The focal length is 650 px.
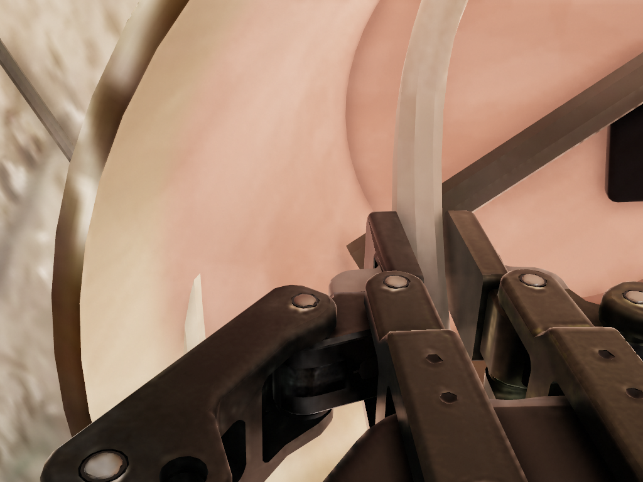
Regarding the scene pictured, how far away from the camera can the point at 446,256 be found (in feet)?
0.541

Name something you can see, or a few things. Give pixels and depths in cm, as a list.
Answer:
- dark metal bar (562, 120): 22.9 cm

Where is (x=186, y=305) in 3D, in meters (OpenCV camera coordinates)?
(-0.030, 0.015, 0.147)

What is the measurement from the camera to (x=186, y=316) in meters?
0.147

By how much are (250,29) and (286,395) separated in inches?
2.65

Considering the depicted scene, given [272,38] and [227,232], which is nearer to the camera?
[272,38]

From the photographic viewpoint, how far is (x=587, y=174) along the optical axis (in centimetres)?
26.6

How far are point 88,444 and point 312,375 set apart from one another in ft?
0.145

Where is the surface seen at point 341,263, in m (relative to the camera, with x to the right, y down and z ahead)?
(0.007, 0.008, 0.247)

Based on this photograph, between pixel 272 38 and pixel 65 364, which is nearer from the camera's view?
pixel 65 364

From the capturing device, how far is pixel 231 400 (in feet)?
0.316

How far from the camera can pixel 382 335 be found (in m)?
0.108

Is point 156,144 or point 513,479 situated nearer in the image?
point 513,479

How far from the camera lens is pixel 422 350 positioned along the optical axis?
0.097 m

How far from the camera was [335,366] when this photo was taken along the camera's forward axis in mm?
119

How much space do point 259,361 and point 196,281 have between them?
0.052 m

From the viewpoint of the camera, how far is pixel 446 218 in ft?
0.542

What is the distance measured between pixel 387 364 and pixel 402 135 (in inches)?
3.39
